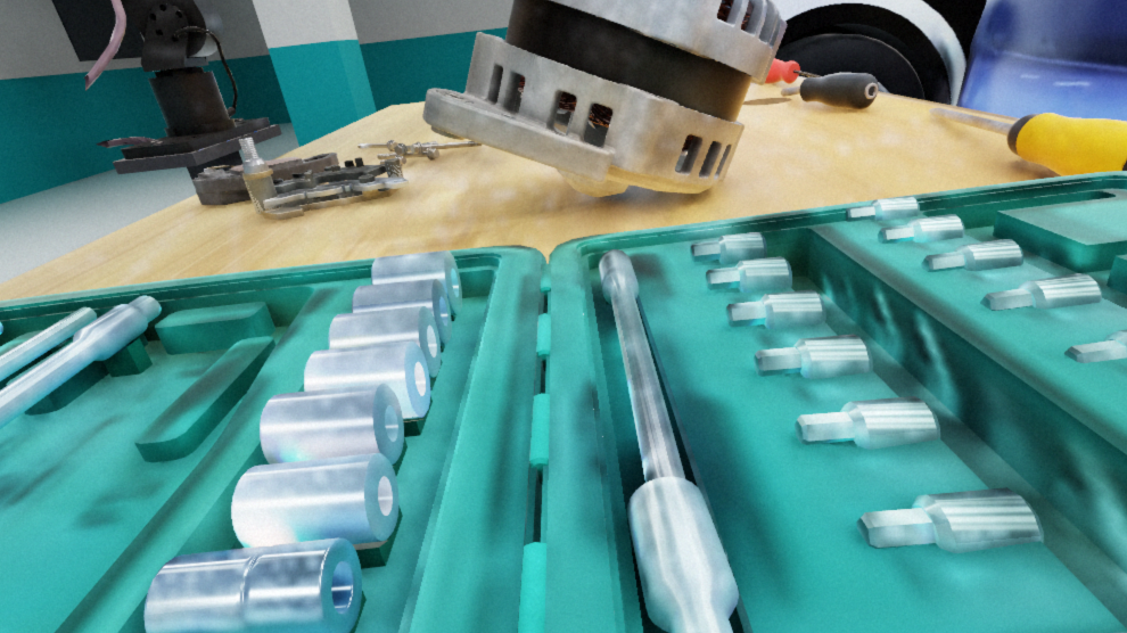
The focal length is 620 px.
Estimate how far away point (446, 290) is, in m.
0.174
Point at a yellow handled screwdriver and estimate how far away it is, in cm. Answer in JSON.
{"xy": [1075, 146], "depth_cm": 26.7}
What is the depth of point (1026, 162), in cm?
32.9
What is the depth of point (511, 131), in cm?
26.9
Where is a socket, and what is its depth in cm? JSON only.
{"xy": [310, 599], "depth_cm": 7.5}
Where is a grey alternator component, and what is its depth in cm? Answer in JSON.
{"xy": [540, 125], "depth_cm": 27.8}
